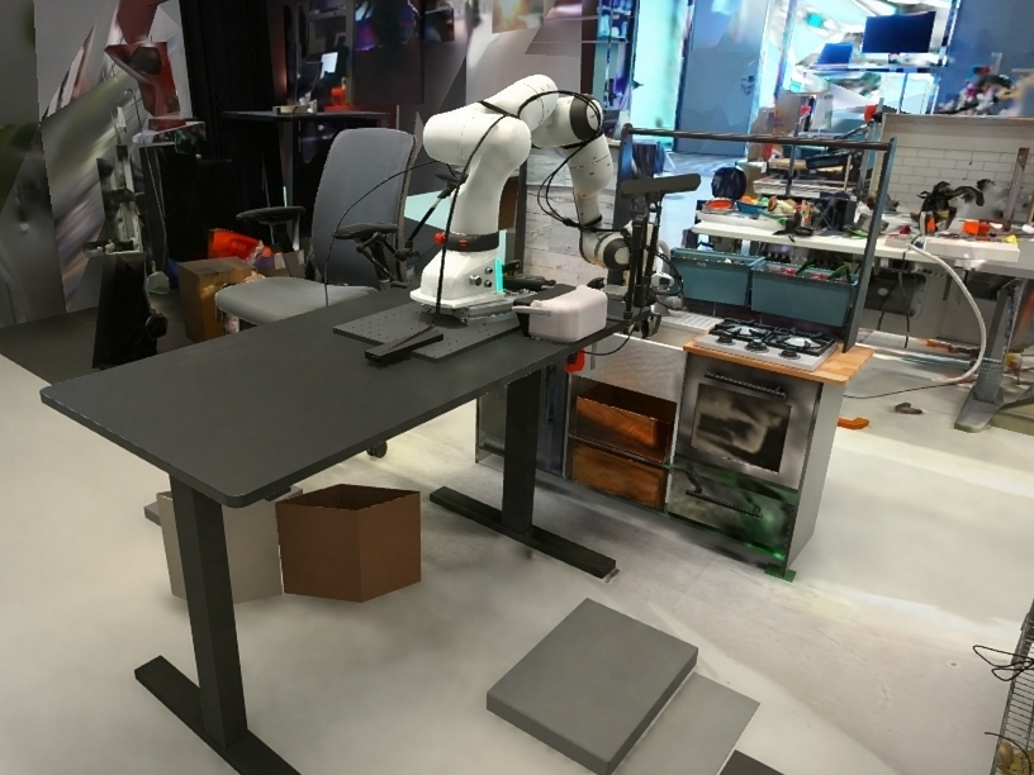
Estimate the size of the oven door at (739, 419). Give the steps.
True span ≈ 32.9 cm
Edge pixels: (680, 406), (809, 435)
Apparent span = √((809 - 680)² + (435 - 406)²) = 132 px
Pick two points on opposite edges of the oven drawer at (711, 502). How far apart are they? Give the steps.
True span ≈ 32.2 cm
Edge pixels: (670, 488), (789, 528)
Apparent span = √((789 - 670)² + (528 - 488)²) = 126 px
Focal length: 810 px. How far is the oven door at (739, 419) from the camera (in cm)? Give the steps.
Distance = focal length × true span / apparent span = 810 × 32.9 / 132 = 201.9 cm
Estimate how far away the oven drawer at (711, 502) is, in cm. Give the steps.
Distance = focal length × true span / apparent span = 810 × 32.2 / 126 = 207.0 cm
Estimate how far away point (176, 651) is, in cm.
189.5
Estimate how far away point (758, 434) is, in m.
2.08
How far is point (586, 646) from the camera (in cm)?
183.0
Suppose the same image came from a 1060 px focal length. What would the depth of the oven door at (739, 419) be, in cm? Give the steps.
Distance = focal length × true span / apparent span = 1060 × 32.9 / 132 = 264.2 cm
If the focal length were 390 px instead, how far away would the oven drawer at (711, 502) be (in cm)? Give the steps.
Distance = focal length × true span / apparent span = 390 × 32.2 / 126 = 99.7 cm
